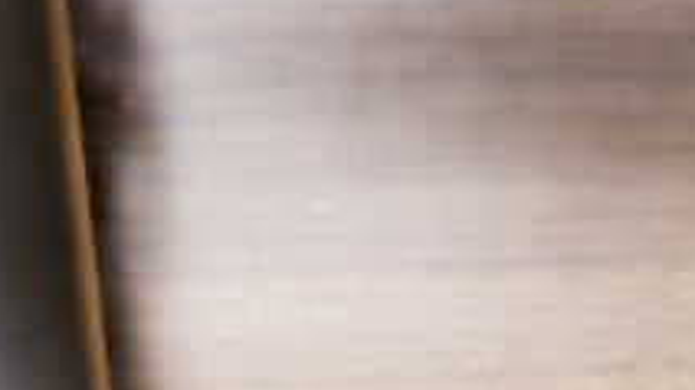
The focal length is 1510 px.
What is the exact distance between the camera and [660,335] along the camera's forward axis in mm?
238

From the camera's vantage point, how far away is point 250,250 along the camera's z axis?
236mm

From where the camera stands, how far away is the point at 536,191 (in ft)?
0.765

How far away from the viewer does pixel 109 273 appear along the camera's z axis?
0.237 meters

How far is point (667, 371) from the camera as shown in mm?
240

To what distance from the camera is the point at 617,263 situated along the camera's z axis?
236 mm

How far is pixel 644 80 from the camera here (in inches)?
9.02

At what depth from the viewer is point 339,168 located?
0.764ft

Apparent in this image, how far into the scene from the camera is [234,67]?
9.02 inches
